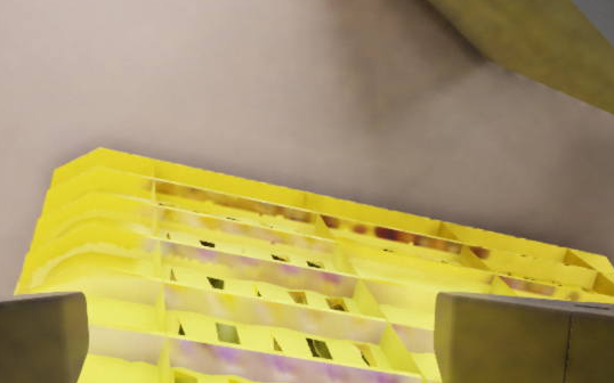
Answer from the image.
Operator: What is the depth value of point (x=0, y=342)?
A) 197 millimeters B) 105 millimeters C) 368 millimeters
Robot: B
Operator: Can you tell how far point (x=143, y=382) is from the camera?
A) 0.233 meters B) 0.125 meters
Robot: A
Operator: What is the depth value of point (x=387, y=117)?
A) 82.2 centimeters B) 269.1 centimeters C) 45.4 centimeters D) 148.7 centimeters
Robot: C
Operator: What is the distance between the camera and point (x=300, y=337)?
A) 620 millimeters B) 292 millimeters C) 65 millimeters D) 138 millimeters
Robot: B
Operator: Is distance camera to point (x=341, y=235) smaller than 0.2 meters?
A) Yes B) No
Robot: B
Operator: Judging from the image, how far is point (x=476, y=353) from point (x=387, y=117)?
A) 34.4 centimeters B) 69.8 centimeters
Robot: A
